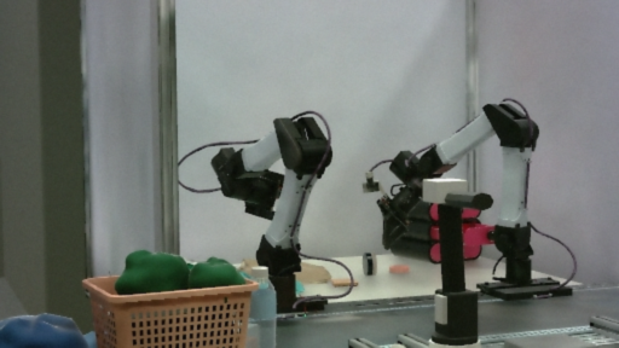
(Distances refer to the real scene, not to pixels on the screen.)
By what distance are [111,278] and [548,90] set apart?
5.325 ft

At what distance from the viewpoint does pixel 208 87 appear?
10.689ft

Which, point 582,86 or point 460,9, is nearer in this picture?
point 582,86

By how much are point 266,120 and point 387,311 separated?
3.228ft

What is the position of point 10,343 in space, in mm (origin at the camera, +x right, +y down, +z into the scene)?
(-487, 276, 1822)

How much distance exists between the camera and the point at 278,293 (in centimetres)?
249.9

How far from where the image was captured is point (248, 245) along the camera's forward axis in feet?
10.935

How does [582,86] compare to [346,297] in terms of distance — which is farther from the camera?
[582,86]

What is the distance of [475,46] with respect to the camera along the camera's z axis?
3514 millimetres

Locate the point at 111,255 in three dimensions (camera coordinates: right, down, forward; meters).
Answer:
(-0.494, 0.204, 2.803)

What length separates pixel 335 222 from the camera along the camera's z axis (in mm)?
3426

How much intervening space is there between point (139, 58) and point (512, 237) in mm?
999

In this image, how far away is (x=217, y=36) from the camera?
10.685 feet

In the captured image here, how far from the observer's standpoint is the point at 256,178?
2.657m

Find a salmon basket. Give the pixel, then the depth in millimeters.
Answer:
(123, 319), 1797 millimeters

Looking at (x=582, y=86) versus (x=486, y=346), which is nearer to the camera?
(x=486, y=346)

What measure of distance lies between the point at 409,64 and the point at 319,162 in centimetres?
115.1

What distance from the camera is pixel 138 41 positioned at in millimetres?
2372
